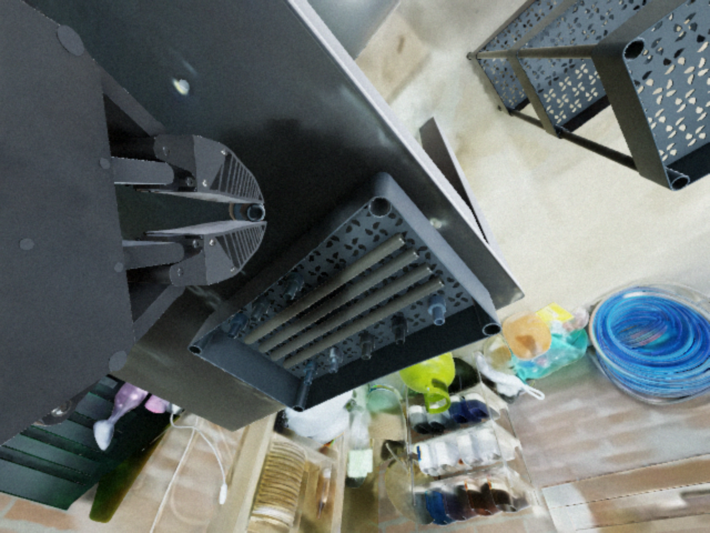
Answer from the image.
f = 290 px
Seen from the camera, the point at column 230, row 495 lies at a depth of 117.5 cm.
The blue hose coil seen at column 669, row 330 appears at a camera distance of 119.9 cm.
Taking depth into account, the black tiered tray rack seen at column 627, row 34 and the point at column 230, row 495 are 165.3 cm apart.
In this image, the depth of the metallic grey pole seen at column 351, row 270 is roughly 30.0 cm.
Looking through the camera, the black tiered tray rack seen at column 627, row 34 is about 27.5 cm away.
The white plastic bag seen at column 514, row 383 has a depth from the camera of 134.2 cm.
